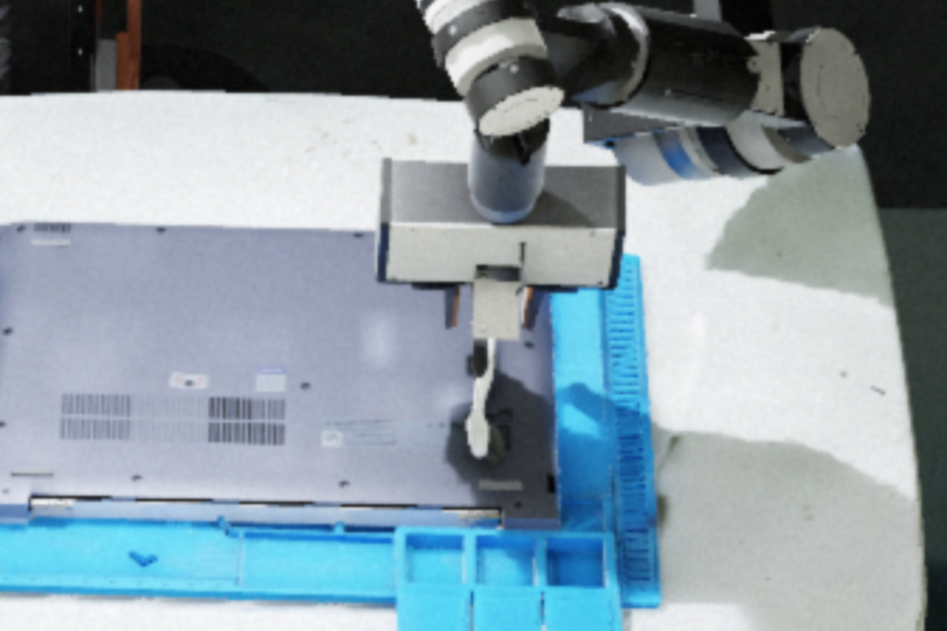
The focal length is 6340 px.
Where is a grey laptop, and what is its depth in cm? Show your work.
Position in the image: (102, 508)
Opposite edges: (28, 509), (501, 515)
Apparent span = sqrt((501 - 28)**2 + (515 - 509)**2) = 473 px
Actual span ~ 28.0 cm
Distance from the camera = focal length * actual span / apparent span = 6340 * 28.0 / 473 = 375.3 cm
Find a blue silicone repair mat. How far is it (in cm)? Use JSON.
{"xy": [486, 564], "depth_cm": 374.3}
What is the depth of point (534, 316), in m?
3.803
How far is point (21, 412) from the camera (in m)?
3.812
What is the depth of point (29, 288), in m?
3.895
